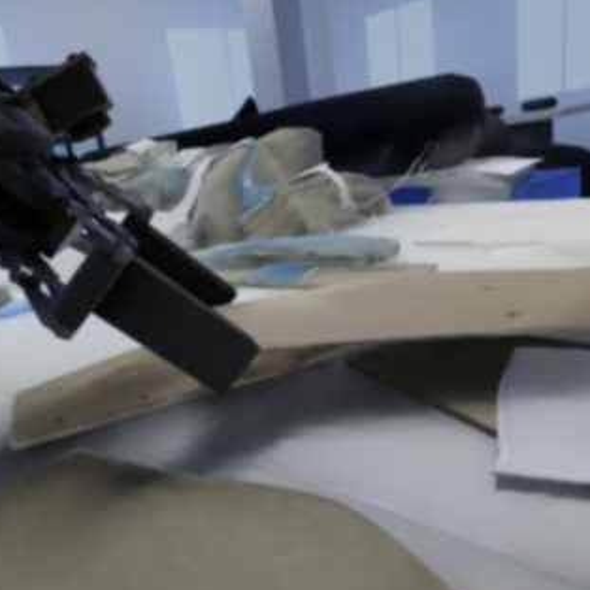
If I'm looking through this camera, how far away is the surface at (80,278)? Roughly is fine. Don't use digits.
Fifteen centimetres
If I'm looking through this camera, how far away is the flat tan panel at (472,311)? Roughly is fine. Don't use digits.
Twenty-three centimetres
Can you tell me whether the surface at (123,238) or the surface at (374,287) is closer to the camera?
The surface at (123,238)
